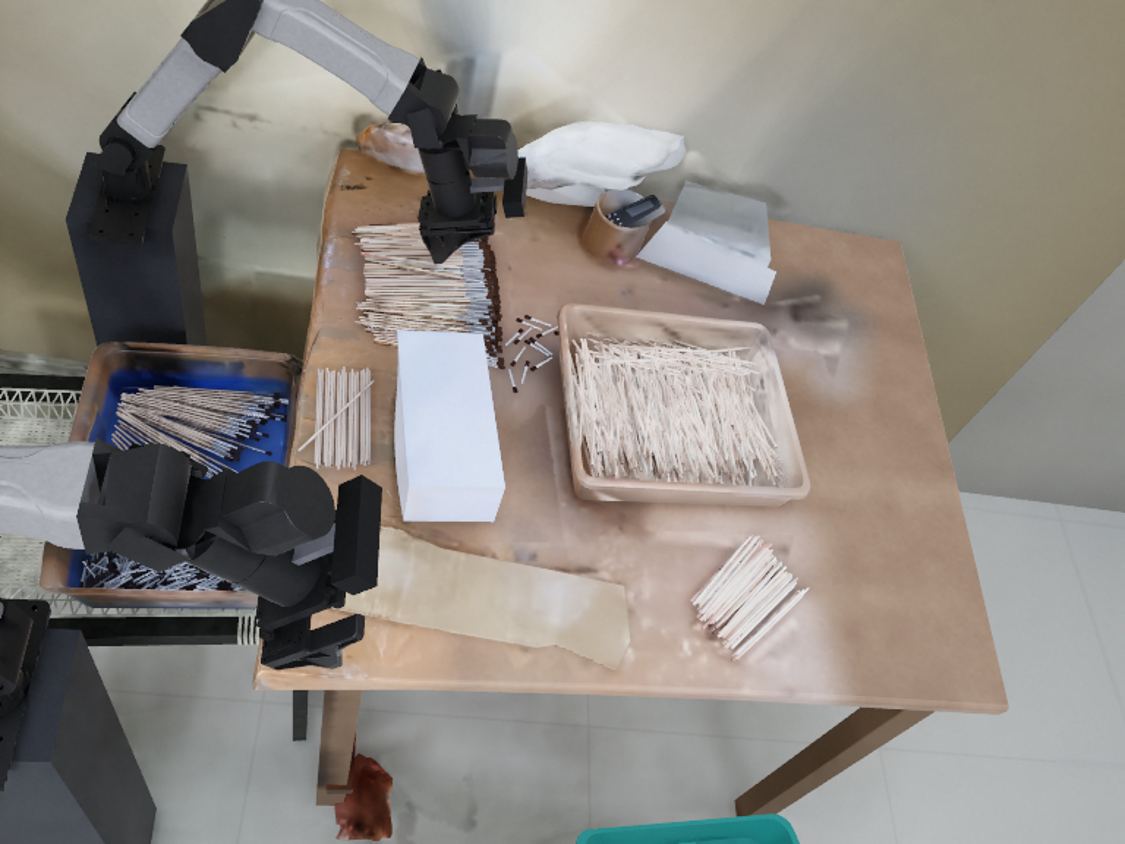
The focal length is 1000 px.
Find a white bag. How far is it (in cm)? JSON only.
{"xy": [608, 154], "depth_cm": 154.1}
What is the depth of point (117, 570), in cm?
136.4
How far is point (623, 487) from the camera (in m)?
1.251
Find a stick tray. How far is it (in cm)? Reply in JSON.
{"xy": [630, 415], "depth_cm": 137.3}
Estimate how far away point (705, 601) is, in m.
1.240
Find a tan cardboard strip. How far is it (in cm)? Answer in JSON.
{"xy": [531, 600], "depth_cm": 120.0}
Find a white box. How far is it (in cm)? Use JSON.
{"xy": [722, 221], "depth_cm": 155.2}
